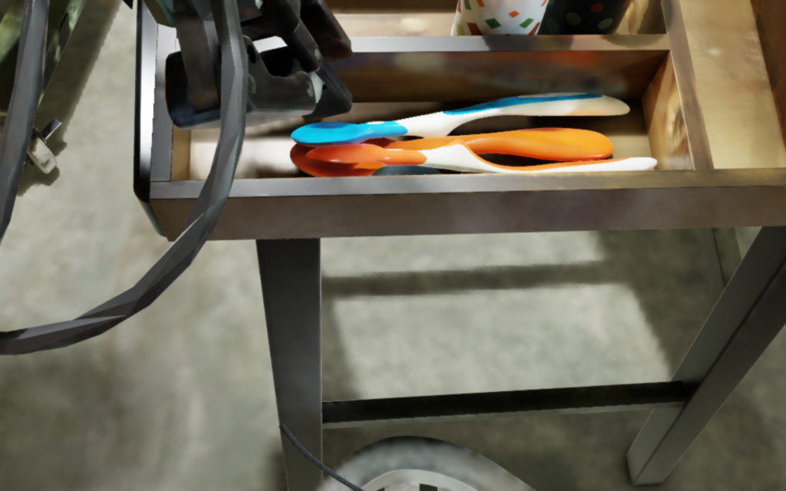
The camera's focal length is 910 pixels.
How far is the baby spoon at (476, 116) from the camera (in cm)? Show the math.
True span ≈ 15.7 cm
Opposite edges: (292, 139), (617, 99)
Span in pixels = √((617 - 292)² + (139 - 99)²) = 327 px
Depth = focal length · true span / span in pixels = 910 · 15.7 / 327 = 43.7 cm
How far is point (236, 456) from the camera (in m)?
1.048
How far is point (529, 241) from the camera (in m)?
1.159
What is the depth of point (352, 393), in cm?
108.0
